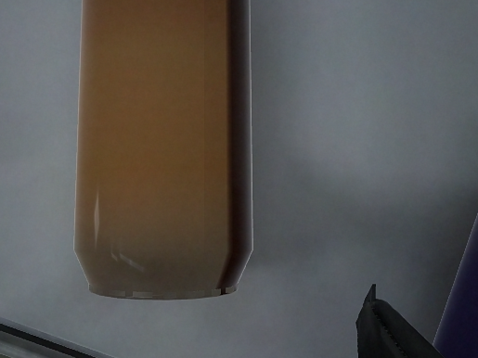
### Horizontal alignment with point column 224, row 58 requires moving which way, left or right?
right

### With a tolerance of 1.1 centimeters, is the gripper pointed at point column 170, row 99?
Nope.

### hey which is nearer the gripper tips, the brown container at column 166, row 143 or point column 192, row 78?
brown container at column 166, row 143

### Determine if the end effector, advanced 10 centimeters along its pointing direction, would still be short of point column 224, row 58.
Nope.

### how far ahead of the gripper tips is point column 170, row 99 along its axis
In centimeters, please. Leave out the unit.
6.0

